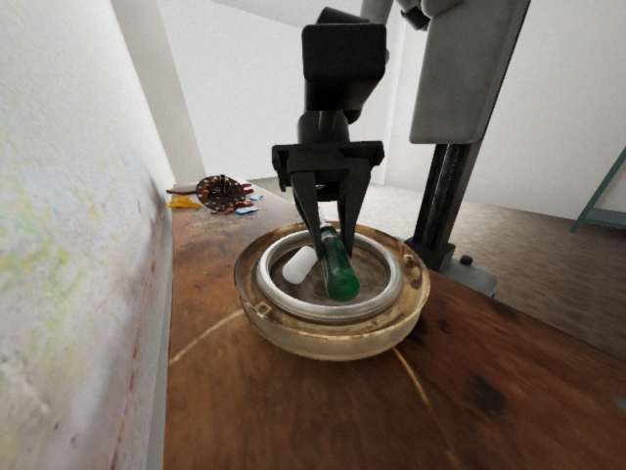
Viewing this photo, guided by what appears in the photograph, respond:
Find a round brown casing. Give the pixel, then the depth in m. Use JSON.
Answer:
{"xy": [362, 340], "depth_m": 0.131}

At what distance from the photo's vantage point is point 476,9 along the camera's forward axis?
38.2 cm

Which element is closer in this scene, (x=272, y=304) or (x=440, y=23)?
(x=272, y=304)

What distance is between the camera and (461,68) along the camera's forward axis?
0.425 meters

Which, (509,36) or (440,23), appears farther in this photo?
(440,23)

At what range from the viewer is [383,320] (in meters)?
0.153

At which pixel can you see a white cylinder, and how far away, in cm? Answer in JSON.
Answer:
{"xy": [299, 270], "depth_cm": 21.1}

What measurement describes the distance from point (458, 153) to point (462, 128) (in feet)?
0.441

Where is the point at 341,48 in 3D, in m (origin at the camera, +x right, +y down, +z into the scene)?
(0.014, -0.089, 0.087)

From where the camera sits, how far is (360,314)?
148mm

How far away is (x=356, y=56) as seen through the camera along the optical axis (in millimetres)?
88

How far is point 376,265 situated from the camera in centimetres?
25.2

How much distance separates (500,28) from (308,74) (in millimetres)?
579

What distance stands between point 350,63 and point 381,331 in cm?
16.0

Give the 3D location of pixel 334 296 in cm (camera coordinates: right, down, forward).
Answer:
(1.5, 4.3, 12.8)

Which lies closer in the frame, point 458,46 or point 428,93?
point 458,46

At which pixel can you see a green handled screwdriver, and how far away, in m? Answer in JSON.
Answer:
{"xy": [348, 290], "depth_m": 0.126}

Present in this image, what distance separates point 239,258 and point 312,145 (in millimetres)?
145

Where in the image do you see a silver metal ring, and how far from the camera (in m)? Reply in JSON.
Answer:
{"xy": [360, 309], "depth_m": 0.149}

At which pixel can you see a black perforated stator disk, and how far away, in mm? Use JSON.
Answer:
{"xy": [222, 200], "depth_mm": 563}

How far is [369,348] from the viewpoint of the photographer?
5.44 inches

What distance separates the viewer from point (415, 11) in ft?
1.593
